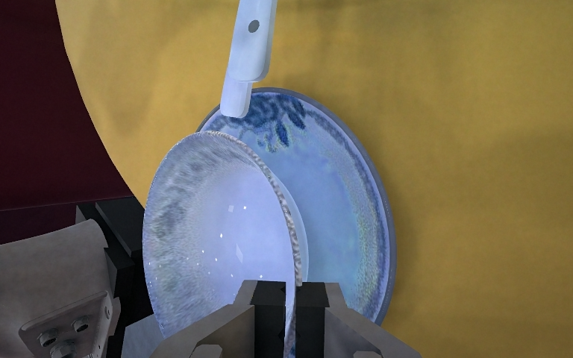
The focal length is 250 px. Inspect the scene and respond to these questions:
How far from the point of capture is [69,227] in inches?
13.40

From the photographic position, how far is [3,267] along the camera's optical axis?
267mm

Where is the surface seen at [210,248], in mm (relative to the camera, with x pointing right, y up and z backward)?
(-49, -45, -159)

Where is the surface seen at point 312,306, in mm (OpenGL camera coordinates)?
(7, -36, -68)

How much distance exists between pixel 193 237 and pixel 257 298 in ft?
0.326

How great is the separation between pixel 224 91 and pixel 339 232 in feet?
0.296

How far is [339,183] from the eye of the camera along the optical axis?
128mm

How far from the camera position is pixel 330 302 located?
0.070 meters

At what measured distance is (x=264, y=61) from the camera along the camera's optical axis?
7.6cm

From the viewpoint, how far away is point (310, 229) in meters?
0.145

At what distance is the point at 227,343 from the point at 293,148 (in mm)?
106

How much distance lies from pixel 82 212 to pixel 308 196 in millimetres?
402

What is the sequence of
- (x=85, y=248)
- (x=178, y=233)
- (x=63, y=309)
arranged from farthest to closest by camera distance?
(x=85, y=248), (x=63, y=309), (x=178, y=233)

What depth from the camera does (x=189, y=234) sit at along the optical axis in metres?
0.156

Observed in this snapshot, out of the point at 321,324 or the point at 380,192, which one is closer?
the point at 321,324

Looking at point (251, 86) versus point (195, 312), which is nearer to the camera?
point (251, 86)

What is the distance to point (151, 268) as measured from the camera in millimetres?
144
